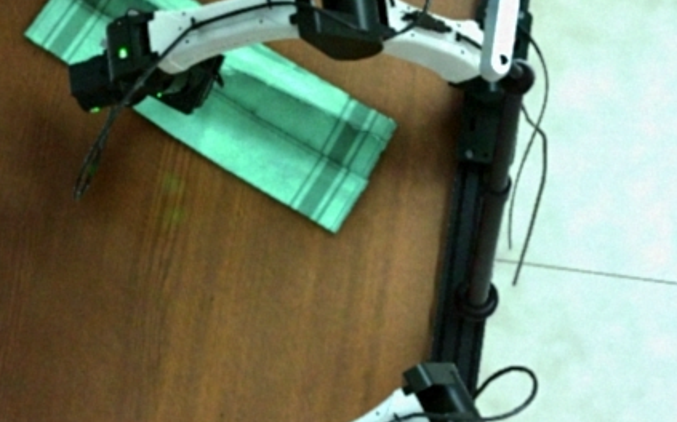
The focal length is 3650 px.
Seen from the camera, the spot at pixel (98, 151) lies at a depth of 14.2 ft.
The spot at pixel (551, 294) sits 17.0 ft from the camera.
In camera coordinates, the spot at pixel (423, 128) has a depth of 14.6 ft.
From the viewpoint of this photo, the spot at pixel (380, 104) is 14.6 ft away.
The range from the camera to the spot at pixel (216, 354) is 14.3 ft.
